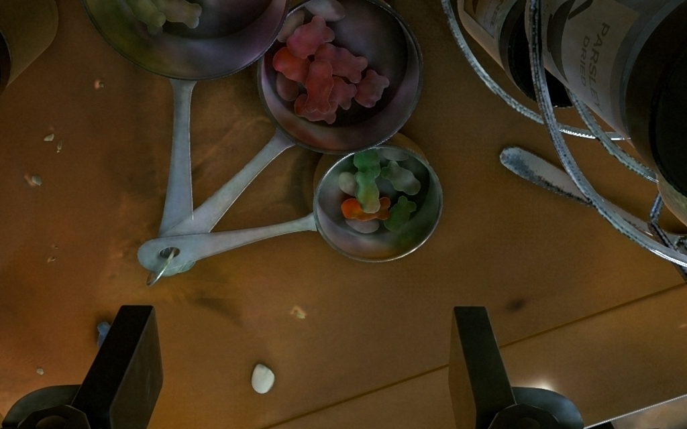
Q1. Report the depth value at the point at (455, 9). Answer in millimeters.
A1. Measured from the camera, the point at (455, 9) is 371 millimeters away.

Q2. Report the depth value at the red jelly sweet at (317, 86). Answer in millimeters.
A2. Measured from the camera, the red jelly sweet at (317, 86) is 364 millimeters away.

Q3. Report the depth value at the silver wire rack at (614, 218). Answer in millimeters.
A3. Measured from the camera, the silver wire rack at (614, 218) is 231 millimeters away.

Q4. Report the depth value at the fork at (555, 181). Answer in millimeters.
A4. Measured from the camera, the fork at (555, 181) is 409 millimeters away.

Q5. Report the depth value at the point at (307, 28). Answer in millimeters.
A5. Measured from the camera, the point at (307, 28) is 361 millimeters away.

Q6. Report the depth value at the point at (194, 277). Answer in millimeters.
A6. Measured from the camera, the point at (194, 277) is 425 millimeters away.

